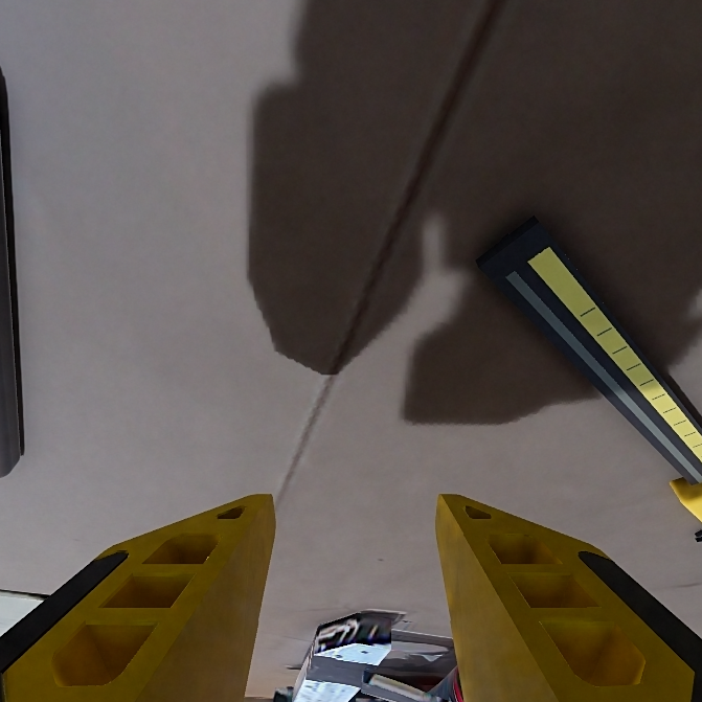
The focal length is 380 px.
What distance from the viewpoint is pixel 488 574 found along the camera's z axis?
0.220 feet

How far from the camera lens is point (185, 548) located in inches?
3.29

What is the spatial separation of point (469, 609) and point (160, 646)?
0.056 m

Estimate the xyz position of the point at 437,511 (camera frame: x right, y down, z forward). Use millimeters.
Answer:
(24, 43, 103)

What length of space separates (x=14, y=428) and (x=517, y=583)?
169mm

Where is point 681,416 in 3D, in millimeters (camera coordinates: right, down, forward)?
(113, 22, 126)

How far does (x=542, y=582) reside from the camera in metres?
0.068

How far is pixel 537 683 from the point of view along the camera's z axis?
0.050 metres

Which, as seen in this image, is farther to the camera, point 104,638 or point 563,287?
point 563,287

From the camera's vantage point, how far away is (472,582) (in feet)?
0.246

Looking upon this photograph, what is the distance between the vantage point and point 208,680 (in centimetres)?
6.7

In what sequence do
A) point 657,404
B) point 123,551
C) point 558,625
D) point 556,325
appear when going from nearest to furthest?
1. point 558,625
2. point 123,551
3. point 556,325
4. point 657,404

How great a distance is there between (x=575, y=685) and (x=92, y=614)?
68 mm

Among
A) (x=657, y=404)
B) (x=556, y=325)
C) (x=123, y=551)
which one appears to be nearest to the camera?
(x=123, y=551)

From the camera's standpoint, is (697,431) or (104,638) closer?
(104,638)

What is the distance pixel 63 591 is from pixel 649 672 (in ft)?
0.285

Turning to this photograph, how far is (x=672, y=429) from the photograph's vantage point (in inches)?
5.17

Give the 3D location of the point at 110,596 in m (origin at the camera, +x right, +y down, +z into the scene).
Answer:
(-0.039, 0.040, 0.064)

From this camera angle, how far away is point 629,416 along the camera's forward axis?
127 millimetres

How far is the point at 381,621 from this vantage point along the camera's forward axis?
325mm

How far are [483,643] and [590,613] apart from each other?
0.021 m

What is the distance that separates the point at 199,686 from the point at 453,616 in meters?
0.055

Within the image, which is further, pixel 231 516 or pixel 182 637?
pixel 231 516
